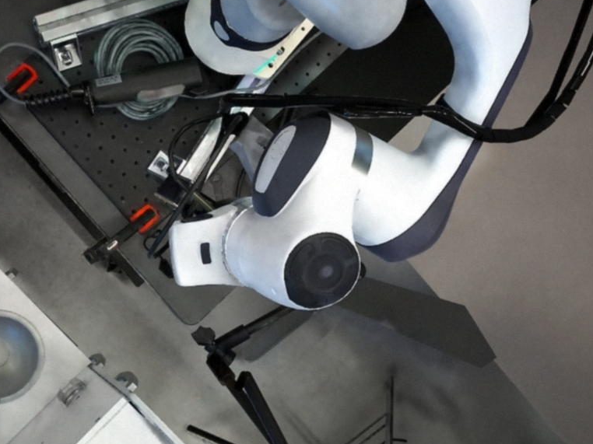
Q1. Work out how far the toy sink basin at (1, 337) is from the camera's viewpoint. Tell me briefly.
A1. It's 1.63 m away.

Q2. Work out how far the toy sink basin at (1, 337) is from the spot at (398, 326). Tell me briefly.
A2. That's roughly 1.05 m.

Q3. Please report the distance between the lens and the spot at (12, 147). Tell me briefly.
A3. 1.95 m.

